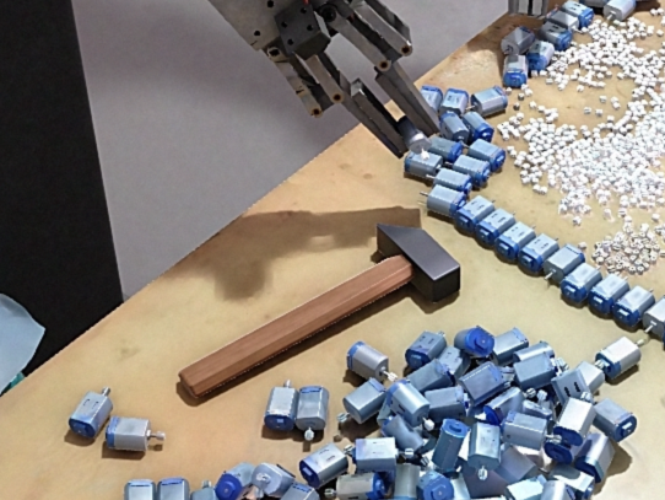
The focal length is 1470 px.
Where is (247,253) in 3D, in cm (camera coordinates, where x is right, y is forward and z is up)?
(-6.1, 106.0, -0.3)

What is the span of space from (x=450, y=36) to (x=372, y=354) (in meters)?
1.62

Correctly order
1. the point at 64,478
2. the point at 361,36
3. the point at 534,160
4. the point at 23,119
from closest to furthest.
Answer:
the point at 64,478, the point at 361,36, the point at 534,160, the point at 23,119

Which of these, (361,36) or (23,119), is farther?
(23,119)

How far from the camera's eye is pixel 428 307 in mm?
1015

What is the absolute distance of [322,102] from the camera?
3.345ft

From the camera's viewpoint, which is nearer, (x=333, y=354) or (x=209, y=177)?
(x=333, y=354)

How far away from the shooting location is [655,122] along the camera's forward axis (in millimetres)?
1148

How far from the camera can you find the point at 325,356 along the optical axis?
986 millimetres

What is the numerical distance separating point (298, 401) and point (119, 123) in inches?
58.42

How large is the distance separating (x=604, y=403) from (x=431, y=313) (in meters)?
0.15

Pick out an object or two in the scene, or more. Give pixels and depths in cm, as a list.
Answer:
- motor [573,381]: 90.9 cm

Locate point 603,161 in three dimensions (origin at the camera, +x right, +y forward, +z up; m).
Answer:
(0.207, 1.116, 0.068)

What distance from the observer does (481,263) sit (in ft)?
3.43

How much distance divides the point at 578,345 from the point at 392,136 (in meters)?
0.20

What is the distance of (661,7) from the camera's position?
126.9 cm

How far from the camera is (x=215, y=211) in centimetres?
219.8

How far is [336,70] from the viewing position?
1.03m
